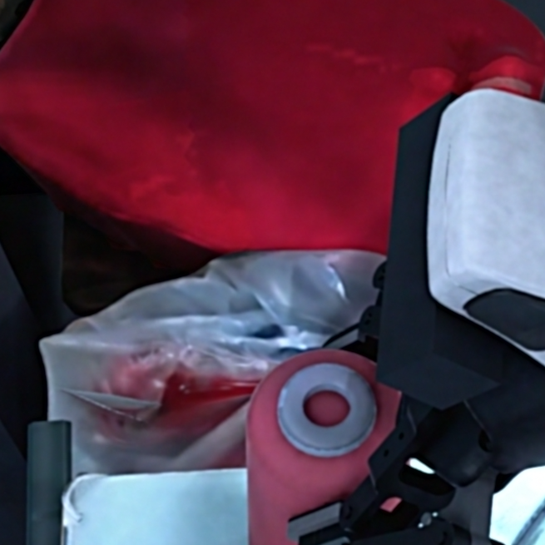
I'd like to know which is nearer the camera: pixel column 449, row 105 or pixel column 170, row 27.
Pixel column 449, row 105.
Now determine: pixel column 504, row 207 or pixel column 280, row 500, which is farther from the camera?
Pixel column 280, row 500.
Judge whether pixel column 261, row 171 lies more than 800mm away from the camera.
Yep.
Please give distance of pixel column 449, row 105 from pixel column 170, row 27.
829mm.
